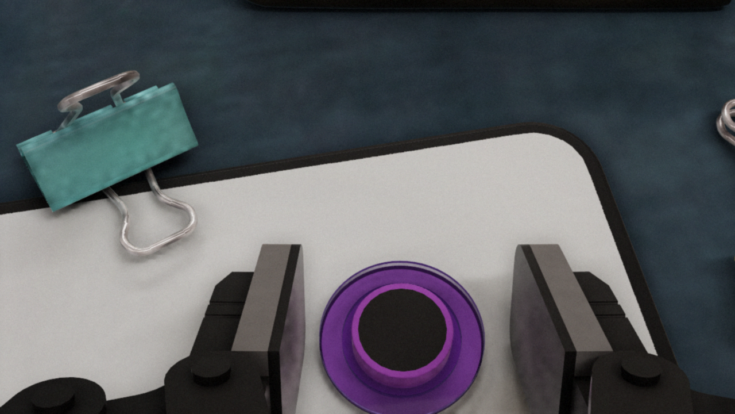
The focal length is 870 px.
Which of these two is further from the camera: point x=115, y=230, point x=607, y=288?
a) point x=607, y=288
b) point x=115, y=230
b) point x=115, y=230

Which of these two is further from the camera: point x=50, y=180, point x=712, y=406?
a) point x=712, y=406
b) point x=50, y=180
b) point x=50, y=180

Tell me if the teal binder clip at pixel x=165, y=131 is nearer to the camera than 20 inches.
a) Yes
b) No
a) Yes

distance from camera to the purple disc at pixel x=400, y=344?
a) 8.6 inches
b) 3.1 inches
c) 4.3 inches
d) 6.1 inches
d) 6.1 inches

Let me know the depth of point x=647, y=309.
a) 9.6 inches
b) 6.5 inches
b) 6.5 inches

distance camera point x=61, y=200
a) 23.9 inches
b) 15.6 inches
c) 10.2 inches
d) 6.7 inches
d) 6.7 inches

